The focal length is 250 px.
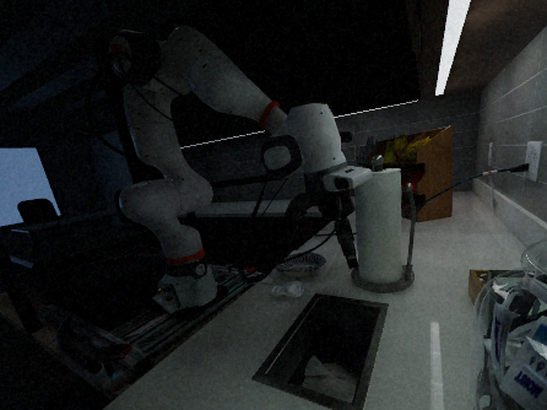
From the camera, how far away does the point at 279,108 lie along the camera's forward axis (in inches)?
25.30

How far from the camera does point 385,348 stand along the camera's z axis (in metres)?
0.405

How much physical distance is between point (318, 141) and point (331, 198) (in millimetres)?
111

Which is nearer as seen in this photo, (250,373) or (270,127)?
(250,373)

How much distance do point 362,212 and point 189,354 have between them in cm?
49.2

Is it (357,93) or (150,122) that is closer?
(150,122)

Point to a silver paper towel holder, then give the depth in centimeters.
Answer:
[371, 287], 58.8 centimeters

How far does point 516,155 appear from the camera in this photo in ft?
2.790

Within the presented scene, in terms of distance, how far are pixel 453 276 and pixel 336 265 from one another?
32.9 centimetres

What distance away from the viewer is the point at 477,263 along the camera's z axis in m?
0.641

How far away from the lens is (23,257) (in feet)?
3.630

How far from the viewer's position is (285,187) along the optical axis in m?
2.435

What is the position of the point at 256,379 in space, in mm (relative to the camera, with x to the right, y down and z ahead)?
(-23, 297, 393)

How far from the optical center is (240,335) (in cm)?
51.8

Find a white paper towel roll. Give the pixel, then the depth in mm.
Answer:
[383, 201], 559 mm

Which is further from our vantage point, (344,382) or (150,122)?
(150,122)

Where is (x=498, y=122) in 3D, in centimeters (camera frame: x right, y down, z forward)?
(108.0, -38.7, 110.8)

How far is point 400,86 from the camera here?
4.865 feet

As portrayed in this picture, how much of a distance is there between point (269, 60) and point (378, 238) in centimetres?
174.6
